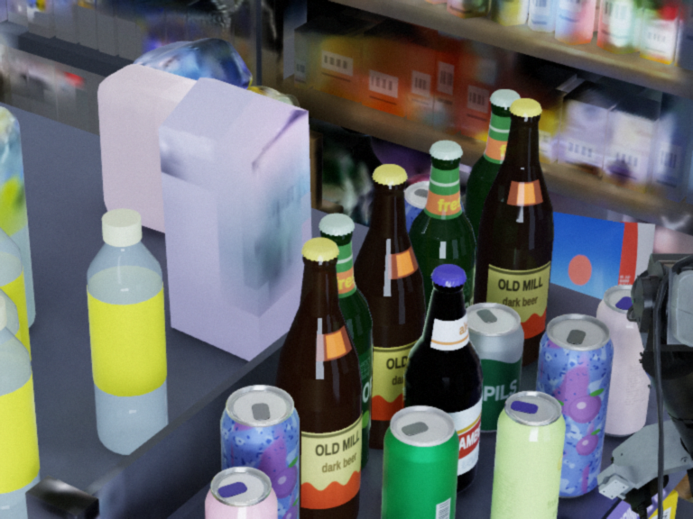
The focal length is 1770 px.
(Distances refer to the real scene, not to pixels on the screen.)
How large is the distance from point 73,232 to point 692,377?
91.6cm

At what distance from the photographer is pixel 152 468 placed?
1.557 metres

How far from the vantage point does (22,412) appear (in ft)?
4.850

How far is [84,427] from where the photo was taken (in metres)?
1.721

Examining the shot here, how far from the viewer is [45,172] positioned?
2.171 metres

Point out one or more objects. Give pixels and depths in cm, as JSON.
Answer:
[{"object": "lilac pack", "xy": [249, 184], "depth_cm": 170.6}, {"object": "short green beer can", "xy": [424, 448], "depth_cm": 151.4}, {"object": "water bottle", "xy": [131, 350], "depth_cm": 161.0}, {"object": "tall light green can", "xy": [541, 444], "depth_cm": 149.5}]

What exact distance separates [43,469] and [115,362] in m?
0.134

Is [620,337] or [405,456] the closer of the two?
[405,456]

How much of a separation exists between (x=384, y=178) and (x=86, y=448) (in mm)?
399

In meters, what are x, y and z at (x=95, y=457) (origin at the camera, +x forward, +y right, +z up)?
(1.680, -0.238, -0.188)

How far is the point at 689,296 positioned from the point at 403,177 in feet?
1.248

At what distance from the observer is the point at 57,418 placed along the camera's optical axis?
1.732 m

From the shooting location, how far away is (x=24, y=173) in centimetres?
216.8

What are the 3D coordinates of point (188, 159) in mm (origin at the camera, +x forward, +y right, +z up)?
(1743, -156, 99)

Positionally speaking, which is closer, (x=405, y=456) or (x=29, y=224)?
(x=405, y=456)

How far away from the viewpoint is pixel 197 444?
160.9cm

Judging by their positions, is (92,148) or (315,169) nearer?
(92,148)

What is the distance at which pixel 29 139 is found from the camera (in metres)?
2.248
